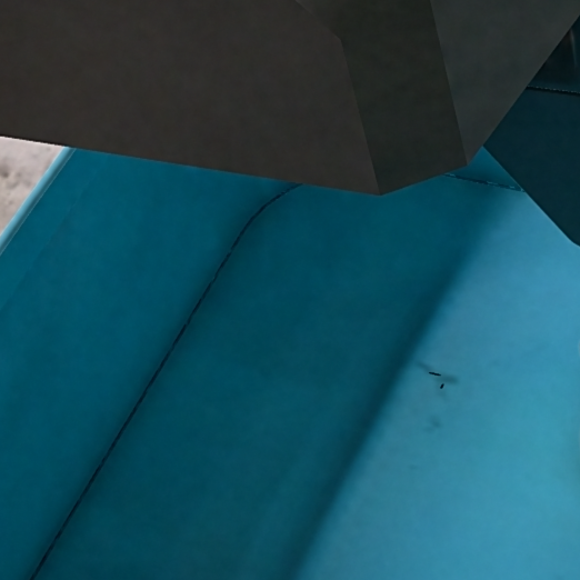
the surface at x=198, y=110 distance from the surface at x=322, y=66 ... 1.6 centimeters.
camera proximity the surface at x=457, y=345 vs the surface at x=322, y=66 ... The surface at x=322, y=66.
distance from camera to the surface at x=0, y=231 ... 41.4 centimeters.
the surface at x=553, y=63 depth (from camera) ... 28.5 centimeters.
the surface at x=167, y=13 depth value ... 20.8 centimeters.
